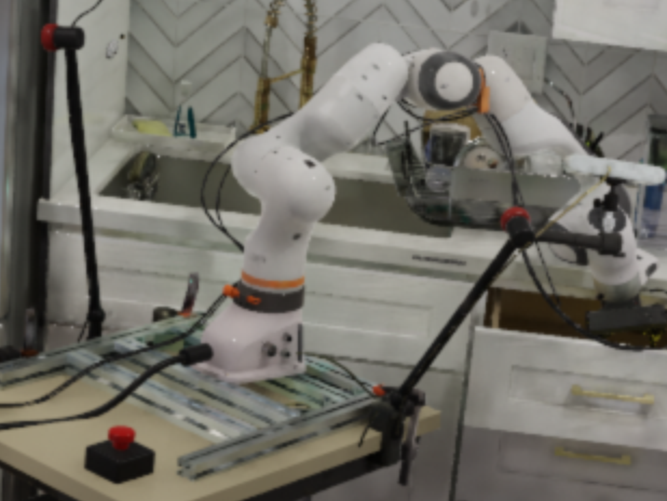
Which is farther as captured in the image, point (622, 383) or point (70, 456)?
point (622, 383)

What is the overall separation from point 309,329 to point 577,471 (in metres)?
0.599

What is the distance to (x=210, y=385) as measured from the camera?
129.40 inches

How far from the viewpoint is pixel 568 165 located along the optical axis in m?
3.095

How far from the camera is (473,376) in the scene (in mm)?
3439

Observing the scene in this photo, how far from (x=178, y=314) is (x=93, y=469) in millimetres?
676

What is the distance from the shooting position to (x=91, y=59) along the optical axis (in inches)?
154.52

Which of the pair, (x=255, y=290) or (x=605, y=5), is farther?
(x=605, y=5)

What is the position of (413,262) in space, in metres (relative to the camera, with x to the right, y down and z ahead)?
(0.153, 0.023, 3.649)

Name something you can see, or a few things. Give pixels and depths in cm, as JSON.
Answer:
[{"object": "dish rack", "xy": [460, 208], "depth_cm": 389.2}]

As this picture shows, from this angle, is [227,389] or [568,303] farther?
[568,303]

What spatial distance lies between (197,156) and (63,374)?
0.915m

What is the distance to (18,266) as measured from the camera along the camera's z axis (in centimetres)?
370.7

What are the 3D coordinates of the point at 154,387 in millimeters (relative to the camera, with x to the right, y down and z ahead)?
(-304, 233, 3254)

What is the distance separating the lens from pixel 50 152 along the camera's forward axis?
3.687m

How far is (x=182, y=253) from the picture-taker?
371.1cm

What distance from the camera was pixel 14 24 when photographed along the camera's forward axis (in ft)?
11.412

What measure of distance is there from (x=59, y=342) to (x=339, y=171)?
2.414 ft
